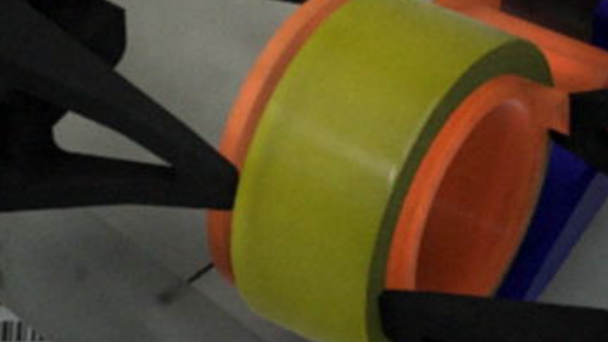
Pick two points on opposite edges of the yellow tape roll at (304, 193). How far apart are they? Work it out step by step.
True size ≈ 9.4 cm
Edge pixels: (283, 327), (455, 12)
Apparent size = √((455 − 283)² + (327 − 12)²) = 359 px
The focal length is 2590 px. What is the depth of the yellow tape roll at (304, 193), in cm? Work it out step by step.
Depth = focal length × true size / apparent size = 2590 × 9.4 / 359 = 67.8 cm
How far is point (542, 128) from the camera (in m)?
0.700
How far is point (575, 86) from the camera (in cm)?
73.1
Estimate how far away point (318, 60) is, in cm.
66.1
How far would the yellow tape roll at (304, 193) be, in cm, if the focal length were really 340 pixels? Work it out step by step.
Depth = focal length × true size / apparent size = 340 × 9.4 / 359 = 8.9 cm
